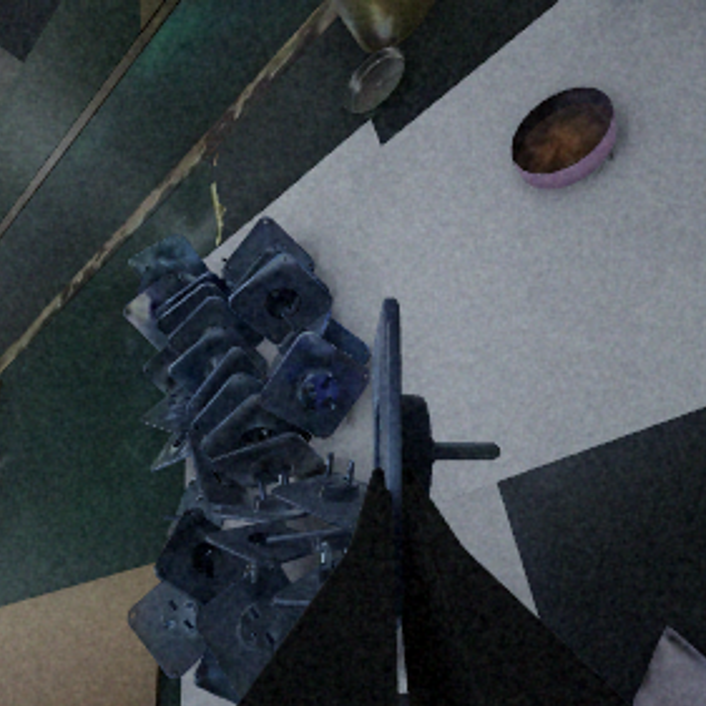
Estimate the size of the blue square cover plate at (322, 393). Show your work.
Physical size ≈ 6.5 cm
Edges: (291, 422), (340, 349)
Size in pixels = √((340 - 291)² + (422 - 349)²) = 88 px
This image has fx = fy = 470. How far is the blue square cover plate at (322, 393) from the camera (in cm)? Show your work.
Depth = focal length × physical size / size in pixels = 470 × 6.5 / 88 = 34.7 cm
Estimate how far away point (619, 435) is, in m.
0.246
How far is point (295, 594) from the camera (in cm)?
27.4
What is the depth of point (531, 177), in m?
0.301
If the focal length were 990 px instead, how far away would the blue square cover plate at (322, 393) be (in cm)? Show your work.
Depth = focal length × physical size / size in pixels = 990 × 6.5 / 88 = 73.1 cm
